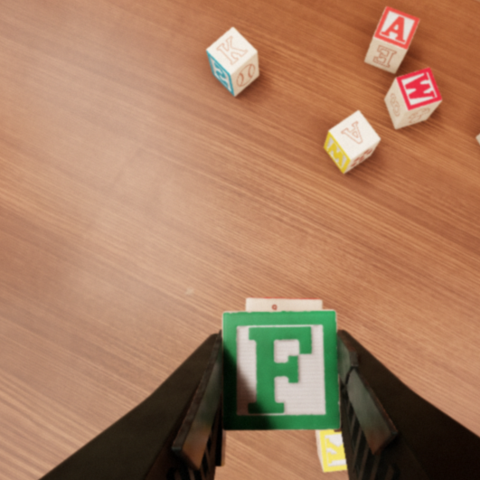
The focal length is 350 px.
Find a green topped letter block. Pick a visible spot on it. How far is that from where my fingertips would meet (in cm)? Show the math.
Where the fingertips would meet: at (280, 352), depth ~ 9.8 cm
Green topped letter block: at (263, 388), depth ~ 8.7 cm
Forward = object depth - fingertip depth = 8.7 - 9.8 = -1.1 cm
Right of the fingertips ~ -0.4 cm
Down from the fingertips ~ 0.8 cm
Total distance = sqrt(forward**2 + right**2 + down**2) = sqrt((-1.1)**2 + (-0.4)**2 + 0.8**2) = 1.4 cm
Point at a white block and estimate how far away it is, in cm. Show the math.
Pixel: (348, 151)
Edge pixels: (330, 156), (371, 126)
Size in the image = sqrt((371 - 330)**2 + (156 - 126)**2) = 51 px
Physical size ~ 4.0 cm
Depth = focal length * physical size / size in the image = 350 * 4.0 / 51 = 27.5 cm
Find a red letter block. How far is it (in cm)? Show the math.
Pixel: (415, 91)
Edge pixels: (405, 75), (420, 121)
Size in the image = sqrt((420 - 405)**2 + (121 - 75)**2) = 48 px
Physical size ~ 4.1 cm
Depth = focal length * physical size / size in the image = 350 * 4.1 / 48 = 29.9 cm
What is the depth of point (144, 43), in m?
0.314
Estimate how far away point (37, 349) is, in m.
0.291
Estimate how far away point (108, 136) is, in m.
0.306
